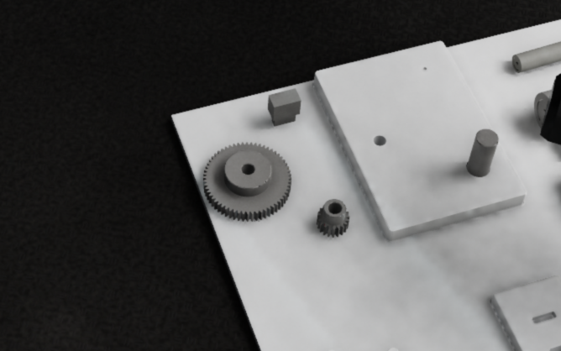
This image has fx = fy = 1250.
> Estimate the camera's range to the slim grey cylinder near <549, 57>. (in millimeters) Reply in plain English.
The slim grey cylinder near <549, 57> lies at roughly 963 millimetres from the camera.
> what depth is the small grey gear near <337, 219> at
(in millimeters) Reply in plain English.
Looking through the camera, the small grey gear near <337, 219> is about 861 millimetres away.
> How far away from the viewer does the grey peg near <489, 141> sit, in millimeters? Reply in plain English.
The picture puts the grey peg near <489, 141> at a depth of 866 millimetres.
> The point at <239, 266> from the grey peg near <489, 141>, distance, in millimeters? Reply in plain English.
In the real scene, the point at <239, 266> and the grey peg near <489, 141> are separated by 192 millimetres, point to point.
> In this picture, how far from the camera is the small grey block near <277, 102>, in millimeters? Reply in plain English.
The depth of the small grey block near <277, 102> is 906 millimetres.
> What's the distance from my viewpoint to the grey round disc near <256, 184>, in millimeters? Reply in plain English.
The z-distance from the camera to the grey round disc near <256, 184> is 871 millimetres.
